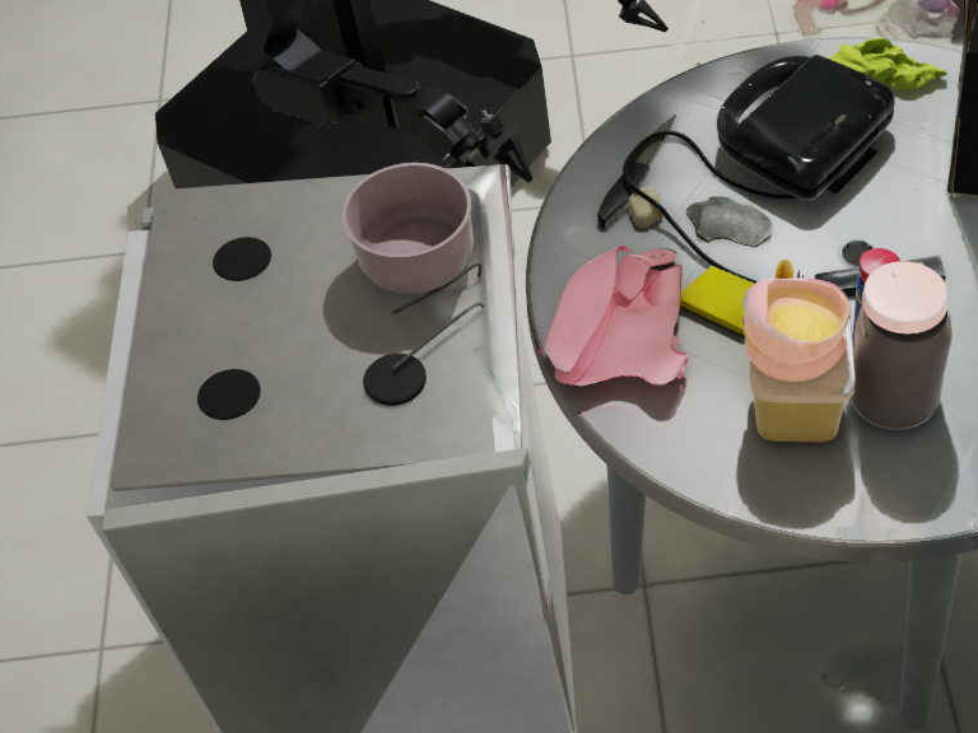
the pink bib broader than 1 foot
No.
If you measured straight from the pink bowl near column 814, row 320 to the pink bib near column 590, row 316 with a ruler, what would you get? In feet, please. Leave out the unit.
1.0
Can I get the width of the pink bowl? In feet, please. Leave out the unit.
0.4
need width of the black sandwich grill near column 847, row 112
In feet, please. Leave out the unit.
0.7
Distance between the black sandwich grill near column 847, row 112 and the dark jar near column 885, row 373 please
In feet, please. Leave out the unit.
1.6
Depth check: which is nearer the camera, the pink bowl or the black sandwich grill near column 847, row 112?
pink bowl
